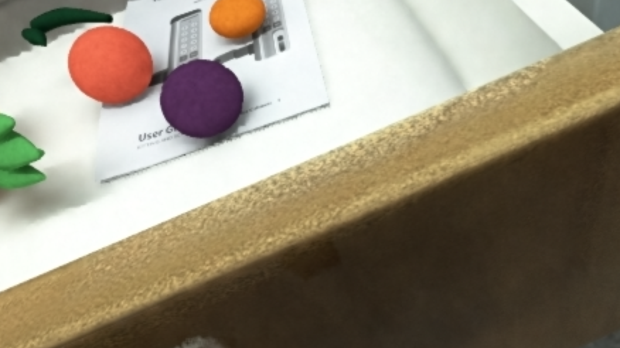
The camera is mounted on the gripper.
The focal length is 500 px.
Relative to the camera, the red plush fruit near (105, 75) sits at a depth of 13in.
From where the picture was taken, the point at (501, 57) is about 8in away.
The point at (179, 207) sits 11in from the camera.
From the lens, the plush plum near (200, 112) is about 11in away.
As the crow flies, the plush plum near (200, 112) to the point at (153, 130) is 2in.
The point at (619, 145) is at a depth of 4in.
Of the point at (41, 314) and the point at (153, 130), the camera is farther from the point at (153, 130).
